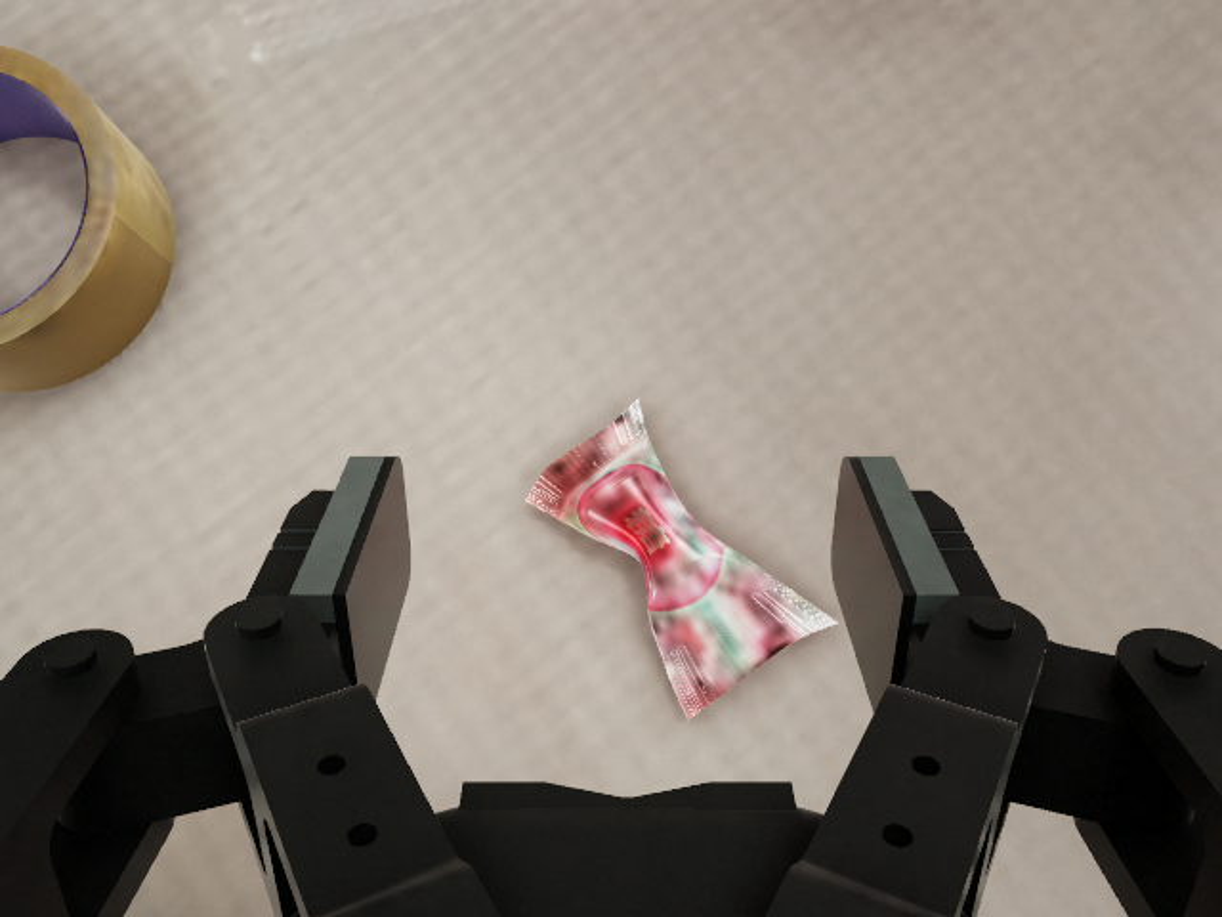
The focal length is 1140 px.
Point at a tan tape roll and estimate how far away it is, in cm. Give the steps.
Pixel: (132, 214)
Edge pixels: (87, 97), (87, 376)
Span in pixels = 376 − 97 = 279 px
Physical span ≈ 8.1 cm
Distance from the camera = focal length × physical span ÷ span in pixels = 1140 × 8.1 ÷ 279 = 33.1 cm
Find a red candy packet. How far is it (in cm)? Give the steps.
Pixel: (728, 635)
Edge pixels: (590, 439), (759, 666)
Span in pixels = √((759 − 590)² + (666 − 439)²) = 283 px
Physical span ≈ 8.3 cm
Distance from the camera = focal length × physical span ÷ span in pixels = 1140 × 8.3 ÷ 283 = 33.4 cm
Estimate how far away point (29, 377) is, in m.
0.335
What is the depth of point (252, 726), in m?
0.104
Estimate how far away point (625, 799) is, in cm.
10.6
